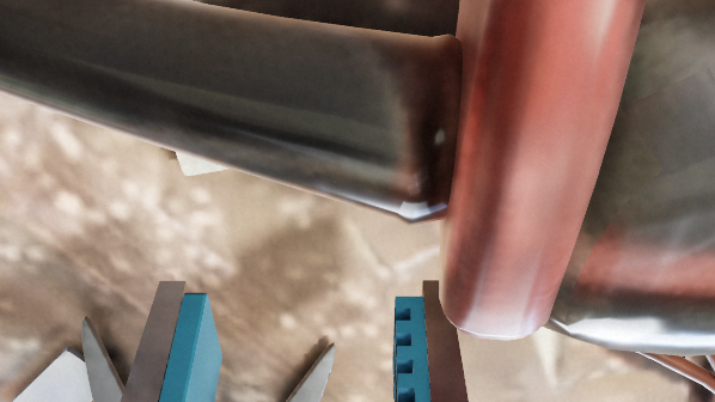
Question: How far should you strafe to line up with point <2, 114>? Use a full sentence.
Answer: Seen from the wrist camera, point <2, 114> is offset from the fingertips by 49 mm left.

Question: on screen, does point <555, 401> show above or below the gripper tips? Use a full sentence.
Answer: Point <555, 401> appears below the gripper tips in the image.

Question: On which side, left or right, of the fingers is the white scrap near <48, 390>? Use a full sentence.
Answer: To reach the white scrap near <48, 390>, the hand has to go left.

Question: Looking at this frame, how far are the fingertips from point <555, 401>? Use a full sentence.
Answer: Distance from the claw tips to point <555, 401> is estimated at 70 mm.

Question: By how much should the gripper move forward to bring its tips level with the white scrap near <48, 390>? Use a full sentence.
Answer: Only counting the approach direction, the white scrap near <48, 390> is forward of the fingertip plane by 16 mm.

